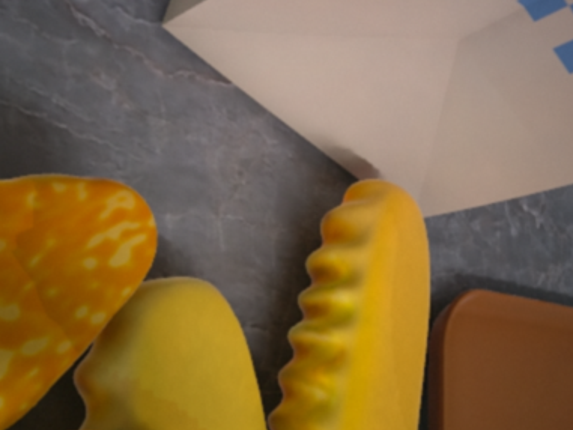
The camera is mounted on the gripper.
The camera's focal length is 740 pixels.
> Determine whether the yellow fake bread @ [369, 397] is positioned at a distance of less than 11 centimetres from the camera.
no
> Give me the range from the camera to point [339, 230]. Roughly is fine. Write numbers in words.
twenty-seven centimetres
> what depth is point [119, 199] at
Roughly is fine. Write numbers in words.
twenty centimetres
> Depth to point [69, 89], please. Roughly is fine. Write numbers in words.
twenty-four centimetres
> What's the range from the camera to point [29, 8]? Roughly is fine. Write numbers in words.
twenty-three centimetres
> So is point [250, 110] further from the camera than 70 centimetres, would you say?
no
